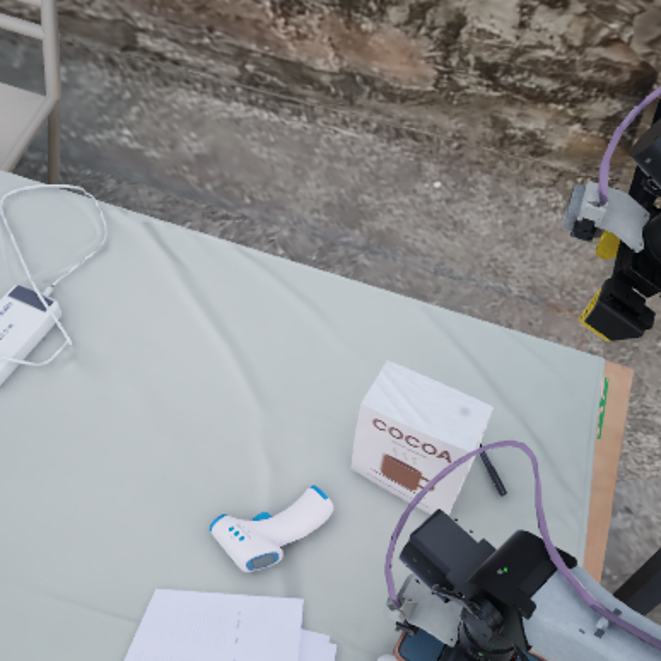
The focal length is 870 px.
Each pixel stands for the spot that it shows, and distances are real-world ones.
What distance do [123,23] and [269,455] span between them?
1.309 metres

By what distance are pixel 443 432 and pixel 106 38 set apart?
4.953 ft

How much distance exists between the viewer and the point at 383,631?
3.256ft

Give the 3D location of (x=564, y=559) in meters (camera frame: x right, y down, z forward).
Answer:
(0.185, 0.181, 0.675)

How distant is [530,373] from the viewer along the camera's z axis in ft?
3.980

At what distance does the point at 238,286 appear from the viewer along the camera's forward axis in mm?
1273

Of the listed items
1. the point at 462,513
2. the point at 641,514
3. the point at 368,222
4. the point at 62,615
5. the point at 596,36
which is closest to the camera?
the point at 62,615

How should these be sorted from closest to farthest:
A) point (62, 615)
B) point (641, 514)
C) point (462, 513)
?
point (62, 615), point (462, 513), point (641, 514)

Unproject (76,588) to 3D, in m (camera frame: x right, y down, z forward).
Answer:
(-0.294, 0.299, 1.007)

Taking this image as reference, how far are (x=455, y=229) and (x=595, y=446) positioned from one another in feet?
2.828

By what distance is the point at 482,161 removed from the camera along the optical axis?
1.990 m

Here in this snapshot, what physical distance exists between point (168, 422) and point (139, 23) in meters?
1.222

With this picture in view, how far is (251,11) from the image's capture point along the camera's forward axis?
1901 millimetres

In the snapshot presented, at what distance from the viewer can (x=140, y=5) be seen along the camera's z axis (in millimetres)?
1983

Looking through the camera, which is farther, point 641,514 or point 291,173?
point 291,173

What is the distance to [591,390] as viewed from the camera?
1.202 metres

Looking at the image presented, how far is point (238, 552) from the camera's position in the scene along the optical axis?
3.283 feet

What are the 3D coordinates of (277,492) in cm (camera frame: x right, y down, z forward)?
(-6.6, 20.4, 108.5)

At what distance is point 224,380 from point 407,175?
3.171ft

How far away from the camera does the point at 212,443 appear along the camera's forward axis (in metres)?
1.120

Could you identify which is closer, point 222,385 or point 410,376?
point 410,376

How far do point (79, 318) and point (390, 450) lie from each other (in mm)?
492

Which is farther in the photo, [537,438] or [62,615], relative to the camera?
[537,438]
